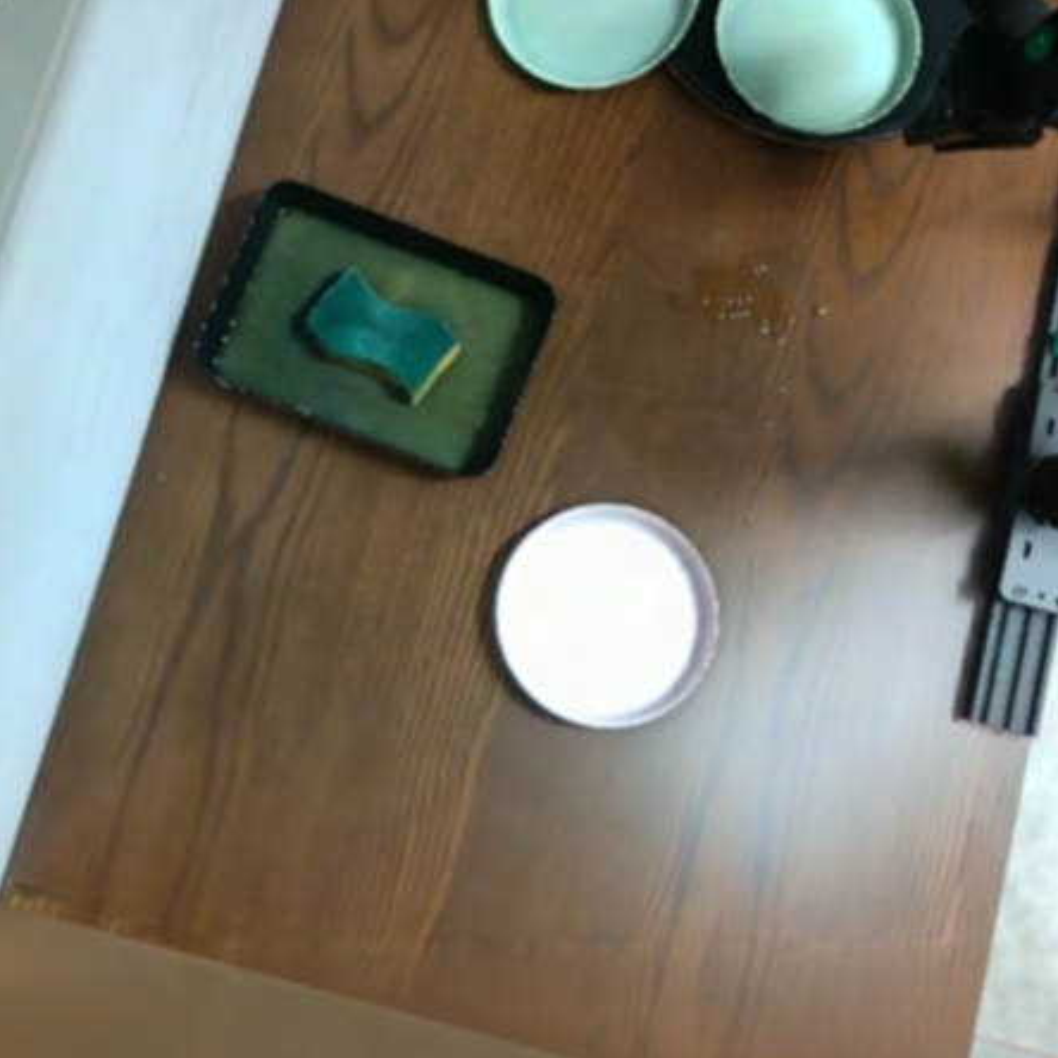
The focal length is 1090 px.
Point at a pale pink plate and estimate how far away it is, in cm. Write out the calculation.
Location: (646, 625)
Endpoints: (607, 505), (607, 726)
Size in the image = 726 − 505 = 221 px
Actual size ≈ 18.6 cm
Distance from the camera = focal length × actual size / size in the image = 1090 × 18.6 / 221 = 91.7 cm
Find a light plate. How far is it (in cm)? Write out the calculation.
Location: (842, 48)
Endpoints: (717, 36), (919, 36)
Size in the image = 919 − 717 = 202 px
Actual size ≈ 18.1 cm
Distance from the camera = focal length × actual size / size in the image = 1090 × 18.1 / 202 = 97.7 cm
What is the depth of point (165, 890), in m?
0.88
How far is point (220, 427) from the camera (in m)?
0.93
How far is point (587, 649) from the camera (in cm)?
91.9
